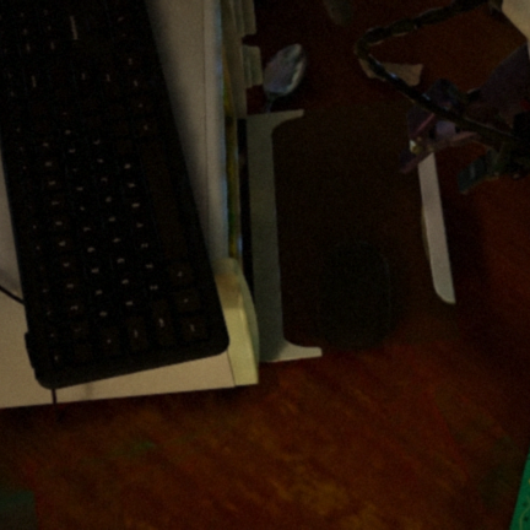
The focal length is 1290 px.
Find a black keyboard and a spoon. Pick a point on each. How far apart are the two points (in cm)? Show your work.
Black keyboard: at (66, 79), depth ≈ 104.7 cm
Spoon: at (281, 81), depth ≈ 134.7 cm
Offset in the image plane ≈ 14.3 cm
Depth offset = 134.7 − 104.7 = 30.0 cm
Total distance = √(offset in the image plane² + depth offset²) = √(14.3² + 30.0²) = 33.2 cm
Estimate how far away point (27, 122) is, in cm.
102.2
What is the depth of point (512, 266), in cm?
123.2
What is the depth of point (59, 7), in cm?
109.4
